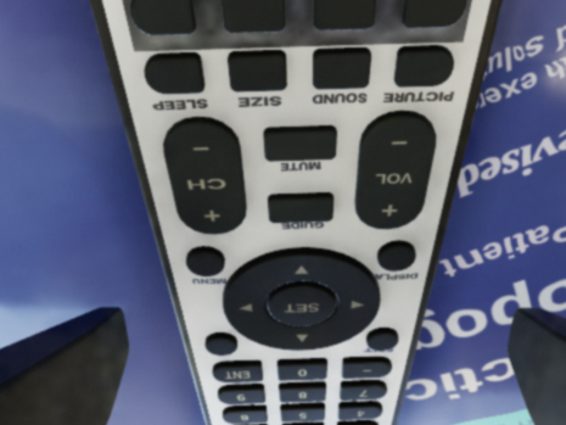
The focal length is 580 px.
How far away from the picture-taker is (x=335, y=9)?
6.8 cm

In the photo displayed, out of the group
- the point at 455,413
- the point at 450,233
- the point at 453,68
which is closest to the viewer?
the point at 453,68

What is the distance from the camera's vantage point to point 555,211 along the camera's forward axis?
0.121m

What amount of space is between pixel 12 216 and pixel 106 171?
24 mm

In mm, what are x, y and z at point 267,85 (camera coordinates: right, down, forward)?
(-2, -16, 75)

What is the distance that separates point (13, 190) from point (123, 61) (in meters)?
0.055

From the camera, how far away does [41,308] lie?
0.463ft

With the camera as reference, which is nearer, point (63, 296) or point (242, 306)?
point (242, 306)

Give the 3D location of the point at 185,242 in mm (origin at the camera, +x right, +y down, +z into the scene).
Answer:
(-16, 5, 97)

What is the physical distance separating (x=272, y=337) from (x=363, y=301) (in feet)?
0.067

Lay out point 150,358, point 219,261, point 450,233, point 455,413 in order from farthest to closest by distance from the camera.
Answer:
point 455,413 > point 150,358 > point 450,233 > point 219,261

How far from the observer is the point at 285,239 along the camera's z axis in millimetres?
97

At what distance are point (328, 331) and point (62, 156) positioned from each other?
60 mm

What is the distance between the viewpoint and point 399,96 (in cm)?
7.8

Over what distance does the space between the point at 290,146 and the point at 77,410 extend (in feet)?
0.167

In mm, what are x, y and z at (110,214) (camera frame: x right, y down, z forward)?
(-35, 1, 120)

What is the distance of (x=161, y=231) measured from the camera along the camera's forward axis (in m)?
0.096

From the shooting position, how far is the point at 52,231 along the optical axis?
0.405 ft

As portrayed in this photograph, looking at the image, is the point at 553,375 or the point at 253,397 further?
the point at 253,397

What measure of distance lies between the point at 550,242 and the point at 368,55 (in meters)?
0.078

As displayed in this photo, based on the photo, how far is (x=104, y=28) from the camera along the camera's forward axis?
71 mm

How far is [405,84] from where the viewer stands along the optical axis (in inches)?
2.97

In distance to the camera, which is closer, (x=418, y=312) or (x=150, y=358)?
(x=418, y=312)
